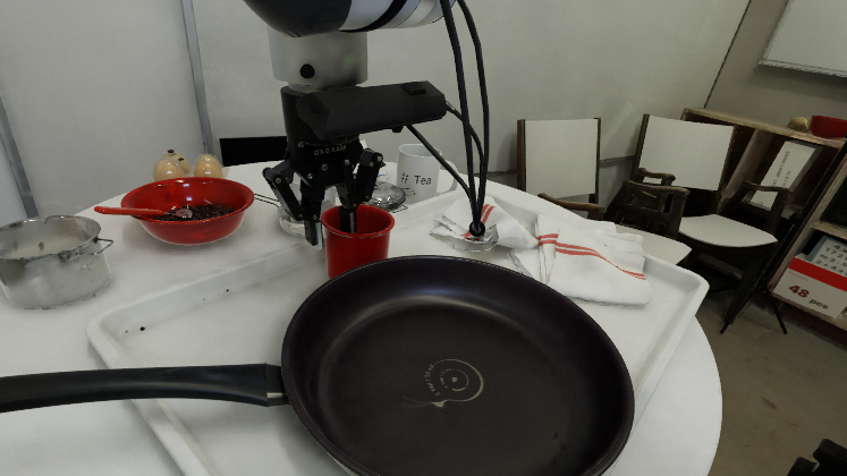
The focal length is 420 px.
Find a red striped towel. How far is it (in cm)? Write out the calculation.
Position in the image: (595, 272)
Edge pixels: (509, 252), (643, 266)
Size in pixels = sqrt((643 - 509)^2 + (266 - 252)^2) = 135 px
True size: about 21.0 cm
Depth = focal length * true size / size in pixels = 420 * 21.0 / 135 = 65.3 cm
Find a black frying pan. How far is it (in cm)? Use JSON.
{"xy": [448, 355], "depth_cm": 44.7}
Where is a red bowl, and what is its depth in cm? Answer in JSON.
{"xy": [226, 196], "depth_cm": 66.1}
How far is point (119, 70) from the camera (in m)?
0.860
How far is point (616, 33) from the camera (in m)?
1.631
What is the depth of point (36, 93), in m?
0.807
